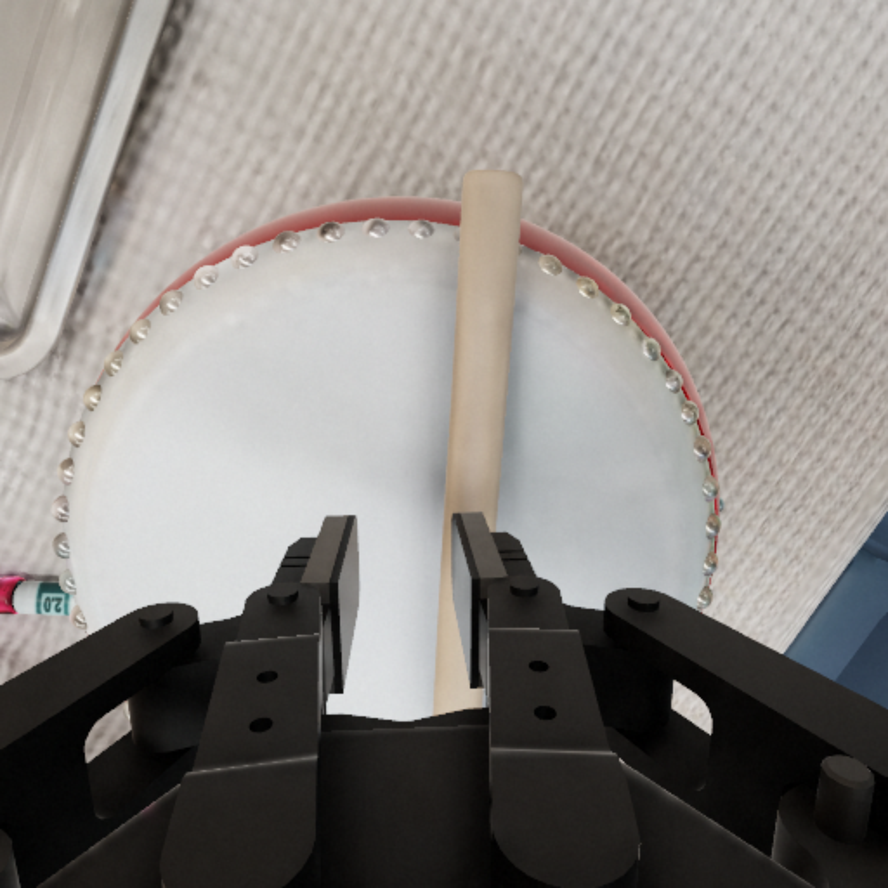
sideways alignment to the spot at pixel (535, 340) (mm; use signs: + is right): 38
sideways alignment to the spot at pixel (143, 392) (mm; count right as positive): -75
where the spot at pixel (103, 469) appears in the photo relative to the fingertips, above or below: above
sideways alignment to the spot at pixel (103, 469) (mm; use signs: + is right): -89
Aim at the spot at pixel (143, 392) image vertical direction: up
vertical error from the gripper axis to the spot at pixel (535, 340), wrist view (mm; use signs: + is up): 44
